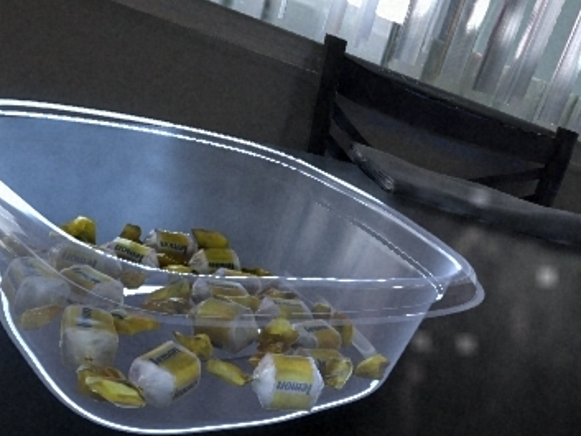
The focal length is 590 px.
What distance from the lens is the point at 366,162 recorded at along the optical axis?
734 millimetres

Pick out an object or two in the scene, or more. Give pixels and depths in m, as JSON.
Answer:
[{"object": "plastic container", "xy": [89, 339], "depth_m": 0.148}, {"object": "dark chair", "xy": [389, 96], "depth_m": 0.907}]

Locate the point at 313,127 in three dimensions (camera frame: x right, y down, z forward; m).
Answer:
(0.035, -0.122, 0.833)

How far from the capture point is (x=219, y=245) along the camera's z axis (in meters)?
0.286

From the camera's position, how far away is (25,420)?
0.521ft

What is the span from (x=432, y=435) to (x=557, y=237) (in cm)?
57.2

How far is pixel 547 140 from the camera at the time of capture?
96.0 cm

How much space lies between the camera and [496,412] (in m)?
0.238

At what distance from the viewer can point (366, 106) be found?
89.8 centimetres

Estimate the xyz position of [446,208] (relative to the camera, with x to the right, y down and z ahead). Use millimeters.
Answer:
(178, -11, 660)

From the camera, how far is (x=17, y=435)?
0.502 feet

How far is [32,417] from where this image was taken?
0.161m
